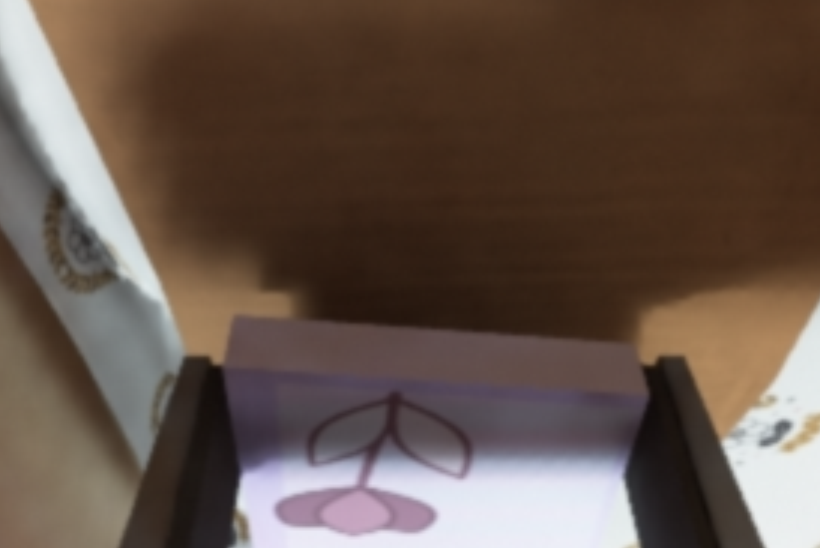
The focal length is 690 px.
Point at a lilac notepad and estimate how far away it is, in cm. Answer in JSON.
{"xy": [432, 531], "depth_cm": 14.1}
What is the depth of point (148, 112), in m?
0.11
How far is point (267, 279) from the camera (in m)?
0.14
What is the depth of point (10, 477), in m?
0.14
